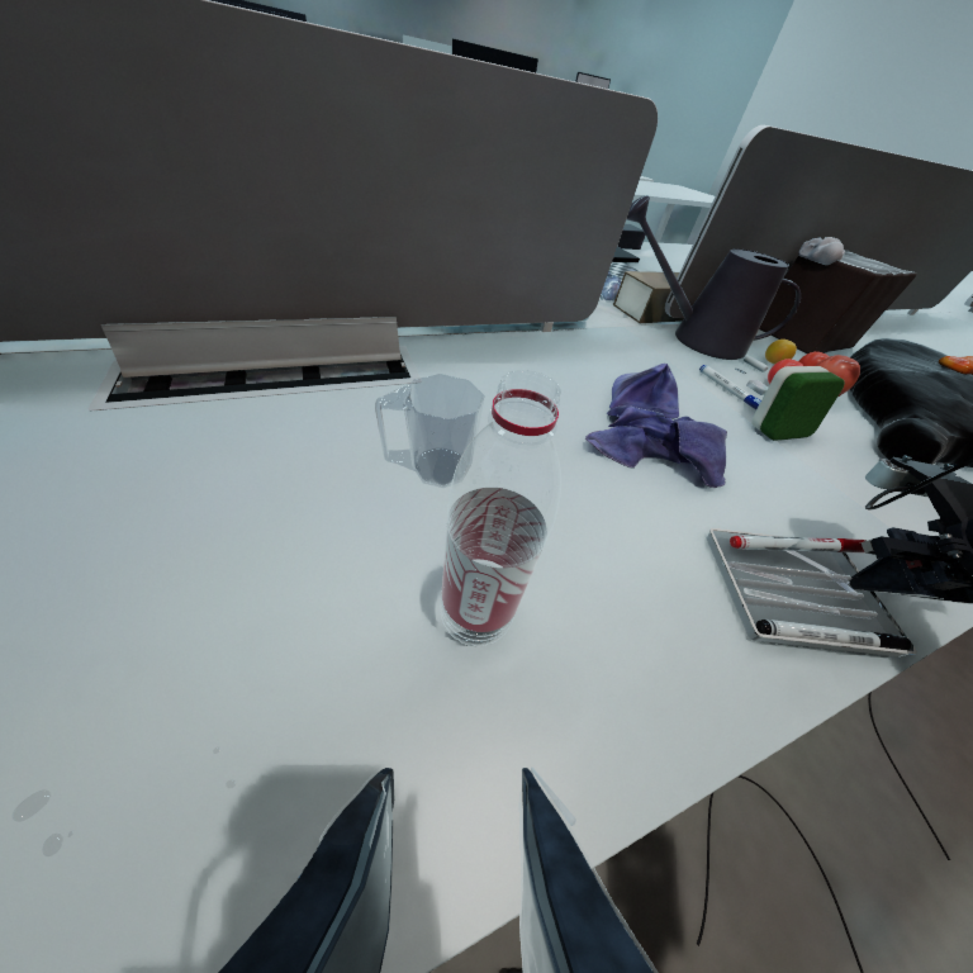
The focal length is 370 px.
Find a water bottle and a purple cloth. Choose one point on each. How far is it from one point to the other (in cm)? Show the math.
Water bottle: pixel (483, 544), depth ≈ 19.5 cm
Purple cloth: pixel (631, 438), depth ≈ 48.6 cm
Difference across the image ≈ 21.5 cm
Depth difference = 48.6 - 19.5 = 29.1 cm
Distance = √(difference across the image² + depth difference²) = √(21.5² + 29.1²) = 36.2 cm
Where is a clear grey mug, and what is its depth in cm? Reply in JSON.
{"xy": [433, 425], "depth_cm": 34.6}
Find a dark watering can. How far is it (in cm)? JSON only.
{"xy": [715, 328], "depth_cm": 74.2}
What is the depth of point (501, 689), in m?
0.283
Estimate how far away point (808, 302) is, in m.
0.824
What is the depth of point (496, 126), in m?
0.491
